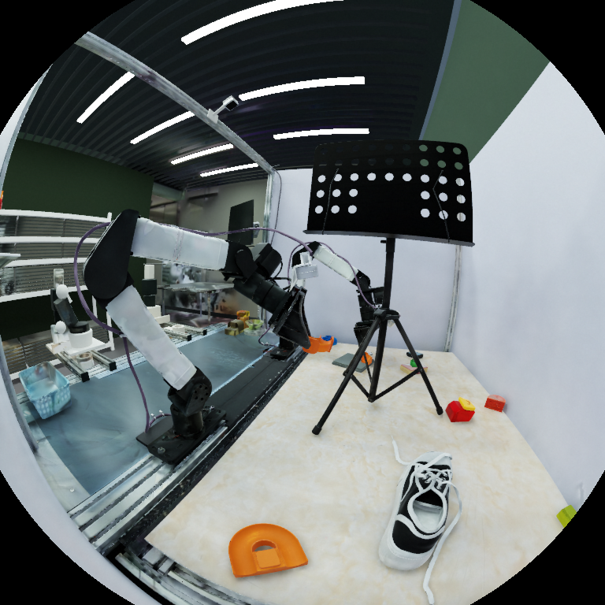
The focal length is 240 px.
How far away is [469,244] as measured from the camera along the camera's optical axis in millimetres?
402

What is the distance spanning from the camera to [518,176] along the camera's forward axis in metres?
0.433

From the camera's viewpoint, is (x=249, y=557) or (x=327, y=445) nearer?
(x=249, y=557)

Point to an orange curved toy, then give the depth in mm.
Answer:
(284, 559), 173 mm

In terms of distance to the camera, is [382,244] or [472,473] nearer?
[472,473]

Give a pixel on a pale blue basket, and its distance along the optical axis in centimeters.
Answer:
[46, 381], 41.6 centimeters

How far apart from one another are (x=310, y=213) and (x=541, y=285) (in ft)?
2.109

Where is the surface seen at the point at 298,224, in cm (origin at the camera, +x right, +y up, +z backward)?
(-2.3, 41.9, -122.8)

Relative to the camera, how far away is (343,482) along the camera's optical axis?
336 millimetres

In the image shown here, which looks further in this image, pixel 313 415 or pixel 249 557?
pixel 313 415

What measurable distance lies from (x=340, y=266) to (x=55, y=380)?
1.088 meters

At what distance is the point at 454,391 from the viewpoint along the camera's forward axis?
64.8 cm

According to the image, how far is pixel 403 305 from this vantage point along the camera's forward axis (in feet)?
3.720

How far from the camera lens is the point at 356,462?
0.387 meters

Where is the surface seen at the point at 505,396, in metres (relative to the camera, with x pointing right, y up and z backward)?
(0.613, -0.285, -0.496)

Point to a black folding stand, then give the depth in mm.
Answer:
[376,217], 504 mm

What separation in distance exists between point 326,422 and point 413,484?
0.291 meters

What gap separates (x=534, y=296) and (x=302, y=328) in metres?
0.625

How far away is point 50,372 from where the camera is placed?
43.8cm

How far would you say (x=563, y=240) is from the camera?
28.9 centimetres
